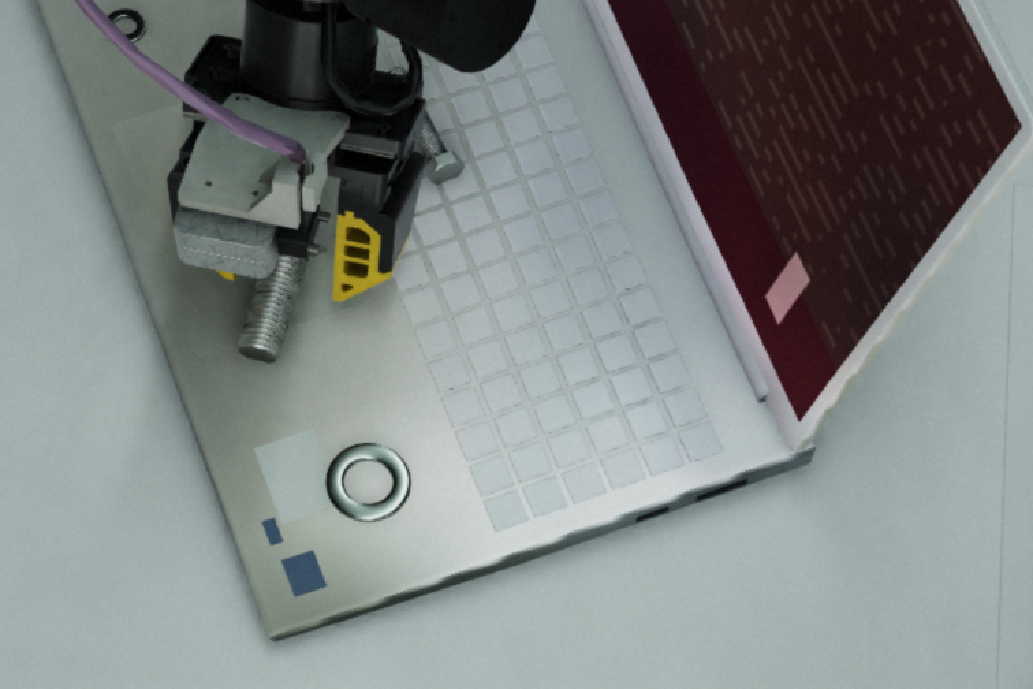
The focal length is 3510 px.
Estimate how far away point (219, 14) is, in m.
1.63
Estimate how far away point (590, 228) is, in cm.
157.8
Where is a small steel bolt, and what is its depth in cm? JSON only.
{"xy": [451, 161], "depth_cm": 157.7}
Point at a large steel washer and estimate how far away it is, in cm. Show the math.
Location: (398, 488)
Opposite edges: (325, 482), (410, 482)
Size in the image = 410 - 325 = 85 px
Actual size: about 3.7 cm
Distance from the camera = focal length * actual size / size in the image = 3510 * 3.7 / 85 = 152.8 cm
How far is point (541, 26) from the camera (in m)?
1.63
